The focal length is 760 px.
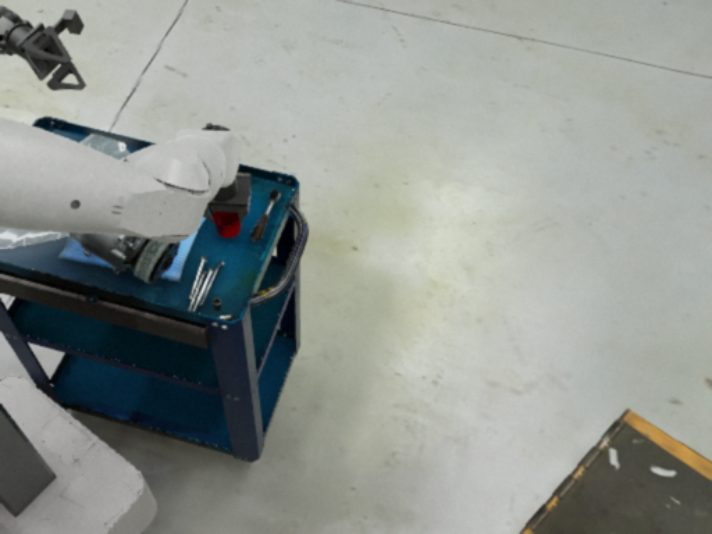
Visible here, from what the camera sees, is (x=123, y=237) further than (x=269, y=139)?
No

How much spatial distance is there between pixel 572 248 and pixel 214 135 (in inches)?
67.15

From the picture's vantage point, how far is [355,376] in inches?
89.62

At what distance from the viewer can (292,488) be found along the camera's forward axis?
2.069 meters

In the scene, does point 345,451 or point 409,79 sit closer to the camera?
point 345,451

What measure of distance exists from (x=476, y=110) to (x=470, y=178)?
363 mm

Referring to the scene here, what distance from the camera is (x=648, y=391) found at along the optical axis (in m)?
2.313

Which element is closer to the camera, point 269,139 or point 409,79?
point 269,139

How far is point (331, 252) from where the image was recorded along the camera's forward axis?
2533mm

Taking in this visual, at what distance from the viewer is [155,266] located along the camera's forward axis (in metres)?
1.424

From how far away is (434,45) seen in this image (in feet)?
10.446

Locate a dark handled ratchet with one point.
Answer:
(263, 220)

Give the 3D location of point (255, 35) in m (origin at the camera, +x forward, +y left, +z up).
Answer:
(3.143, 0.420, 0.964)

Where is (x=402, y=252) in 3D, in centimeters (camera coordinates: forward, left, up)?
(255.3, -15.7, 4.9)

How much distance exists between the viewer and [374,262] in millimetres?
2522

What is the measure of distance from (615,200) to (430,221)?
69.9 centimetres

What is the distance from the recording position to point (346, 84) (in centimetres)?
301.1

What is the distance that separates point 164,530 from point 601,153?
2036 millimetres
